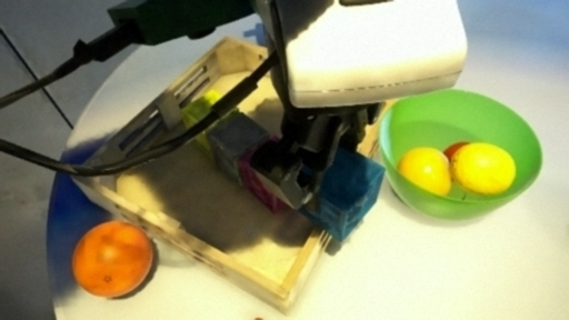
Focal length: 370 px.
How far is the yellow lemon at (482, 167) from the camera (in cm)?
36.3
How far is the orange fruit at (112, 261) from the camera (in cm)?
34.1
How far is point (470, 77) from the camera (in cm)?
55.2
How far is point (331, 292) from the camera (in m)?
0.369
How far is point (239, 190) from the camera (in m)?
0.446
